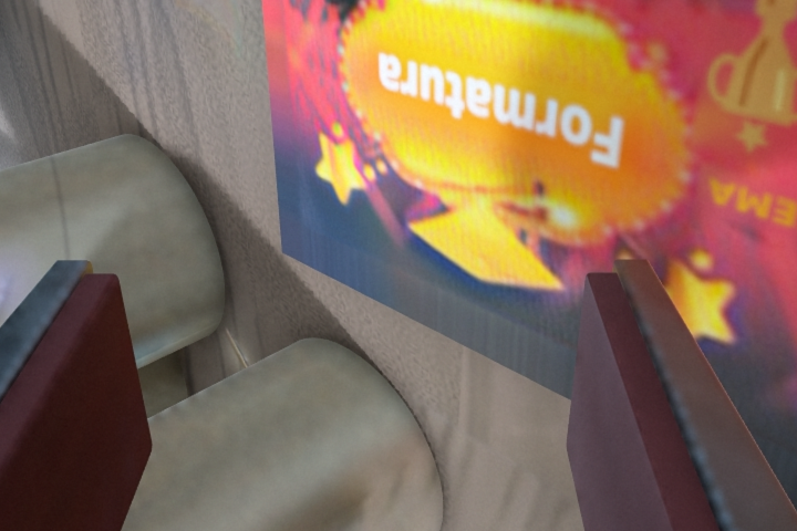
- Pixel (708,315) left of the gripper? Return a boolean.
- False
- distance gripper fingertips→pixel (767,246)?
- 2.4 inches.
- If the end effector travels 3 inches straight along where it's pointed, does it stop short of pixel (708,315)? Return a boolean.
- False
